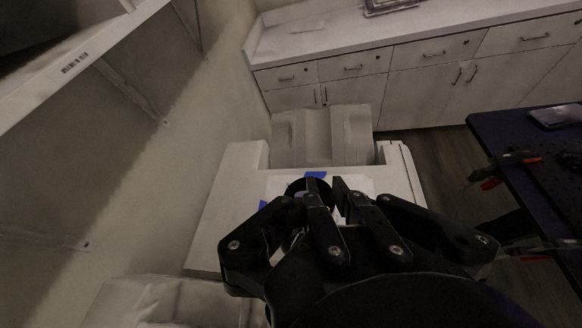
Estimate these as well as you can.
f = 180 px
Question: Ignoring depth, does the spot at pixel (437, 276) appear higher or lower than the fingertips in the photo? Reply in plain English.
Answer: The spot at pixel (437, 276) is lower in the photo.

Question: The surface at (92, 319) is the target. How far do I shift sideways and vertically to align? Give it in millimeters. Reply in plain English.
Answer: Move 353 mm to the left and 257 mm down.

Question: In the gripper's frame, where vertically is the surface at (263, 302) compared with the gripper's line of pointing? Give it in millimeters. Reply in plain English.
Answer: Estimate: 280 mm down.

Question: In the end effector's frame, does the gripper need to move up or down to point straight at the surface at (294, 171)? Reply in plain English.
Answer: In the tool frame, pointing straight at the surface at (294, 171) requires the gripper to move down.

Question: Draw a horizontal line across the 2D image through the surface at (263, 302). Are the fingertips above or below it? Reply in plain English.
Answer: In the 2D image, the fingertips are above the surface at (263, 302).

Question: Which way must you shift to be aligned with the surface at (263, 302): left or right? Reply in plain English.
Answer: For the surface at (263, 302), it's left.

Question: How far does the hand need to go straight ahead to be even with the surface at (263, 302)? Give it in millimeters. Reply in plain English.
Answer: Roughly 87 mm.

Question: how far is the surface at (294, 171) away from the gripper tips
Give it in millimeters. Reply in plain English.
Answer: The surface at (294, 171) is 347 mm away.

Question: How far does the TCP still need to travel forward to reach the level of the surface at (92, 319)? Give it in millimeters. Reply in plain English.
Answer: That'd be 46 mm.

